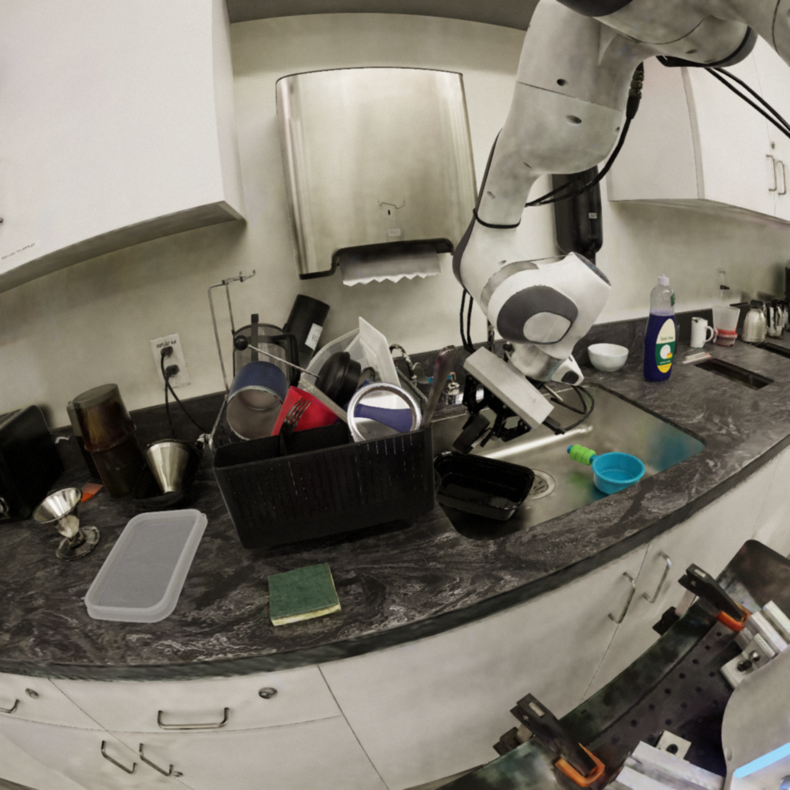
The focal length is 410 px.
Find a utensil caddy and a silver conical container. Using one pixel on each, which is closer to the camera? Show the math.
Utensil caddy: at (305, 469), depth: about 44.2 cm
Silver conical container: at (54, 515), depth: about 49.9 cm
Compare the depths: 44.2 < 49.9
Closer: utensil caddy
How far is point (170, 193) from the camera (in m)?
0.428
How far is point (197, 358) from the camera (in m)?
0.814
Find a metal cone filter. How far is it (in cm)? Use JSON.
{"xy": [173, 464], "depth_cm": 63.6}
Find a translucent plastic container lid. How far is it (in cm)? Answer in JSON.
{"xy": [151, 576], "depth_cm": 45.8}
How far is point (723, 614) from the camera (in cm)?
30.5
